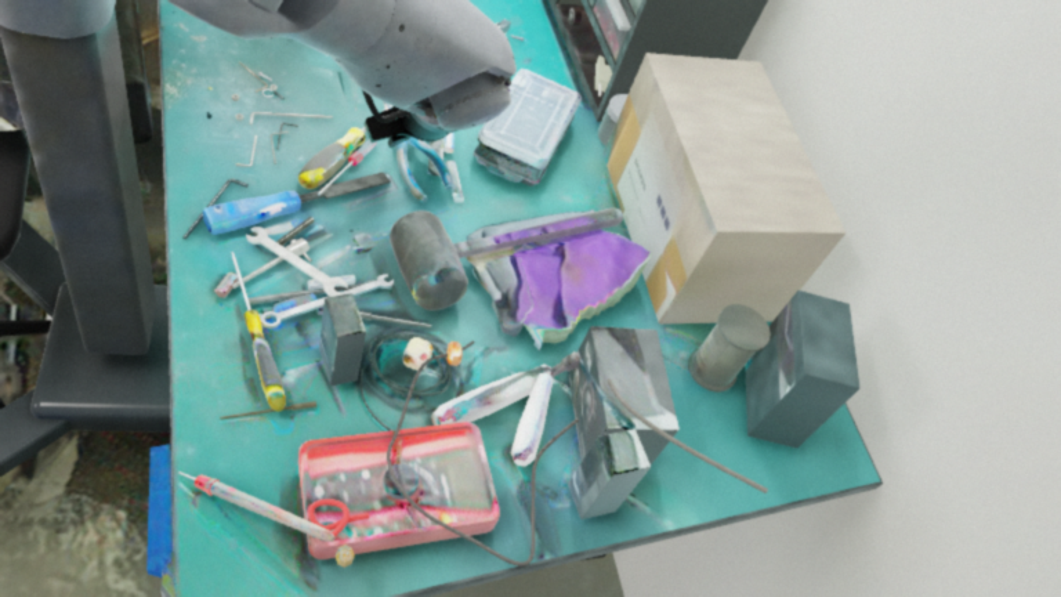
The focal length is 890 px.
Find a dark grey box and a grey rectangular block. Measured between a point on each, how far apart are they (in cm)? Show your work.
Dark grey box: at (795, 358), depth ≈ 92.0 cm
Grey rectangular block: at (608, 453), depth ≈ 81.2 cm
Gap in the image plane ≈ 21.8 cm
Depth gap = 92.0 − 81.2 = 10.8 cm
Total distance = √(gap in the image plane² + depth gap²) = √(21.8² + 10.8²) = 24.3 cm
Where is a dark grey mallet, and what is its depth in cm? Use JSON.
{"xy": [416, 237], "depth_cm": 96.4}
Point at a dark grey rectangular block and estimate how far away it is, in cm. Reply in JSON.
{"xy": [337, 340], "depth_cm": 83.5}
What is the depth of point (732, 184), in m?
0.97
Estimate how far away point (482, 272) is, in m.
1.01
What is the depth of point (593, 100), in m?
1.26
